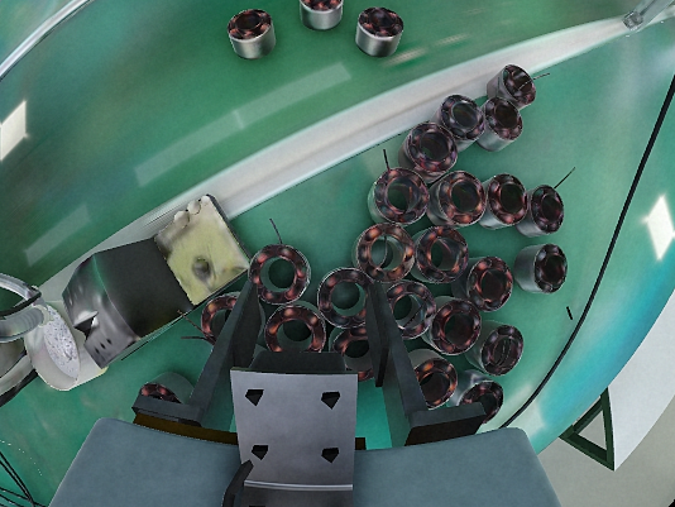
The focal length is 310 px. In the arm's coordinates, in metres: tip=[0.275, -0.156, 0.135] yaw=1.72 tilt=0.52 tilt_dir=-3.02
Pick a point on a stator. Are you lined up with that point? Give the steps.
Stator: at (504, 195)
Going straight down, the gripper lands at: (315, 292)
Error right in the image ≈ 0.173 m
Error up in the image ≈ 0.080 m
Image right, in the arm's axes = (cos(yaw), sin(yaw)) = (cos(1.72), sin(1.72)) = (-0.149, 0.989)
Image up, in the arm's axes = (-sin(yaw), cos(yaw)) = (-0.989, -0.149)
Move = error right × image right + error up × image up = 0.173 × (-0.149, 0.989) + 0.080 × (-0.989, -0.149) = (-0.105, 0.159) m
New position = tip + move = (0.275, -0.156) + (-0.105, 0.159) = (0.170, 0.003) m
Length of the move = √((-0.105)² + 0.159²) = 0.191 m
Lined up (within 0.02 m)? 0.191 ≥ 0.02, so no
